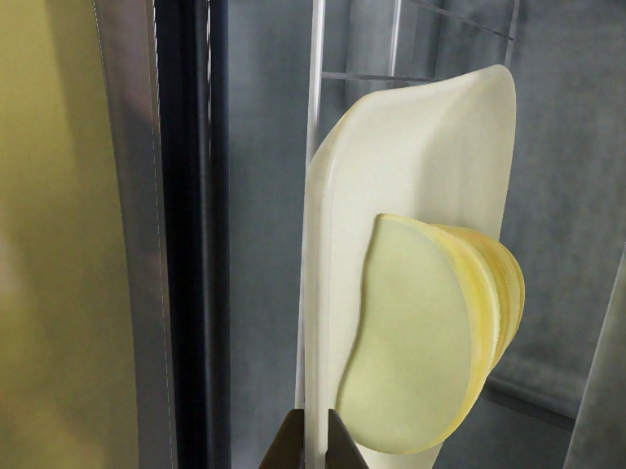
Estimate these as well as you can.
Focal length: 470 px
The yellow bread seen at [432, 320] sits 4 inches from the camera.
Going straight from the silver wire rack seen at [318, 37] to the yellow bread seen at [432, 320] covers 3 inches.
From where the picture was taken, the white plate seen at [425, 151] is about 5 inches away.
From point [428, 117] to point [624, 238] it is 9 inches.
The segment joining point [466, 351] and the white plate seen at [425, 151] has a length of 2 inches.
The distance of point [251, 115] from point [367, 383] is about 4 inches.
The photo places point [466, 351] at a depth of 4 inches.
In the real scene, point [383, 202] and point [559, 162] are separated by 9 inches, point to point.
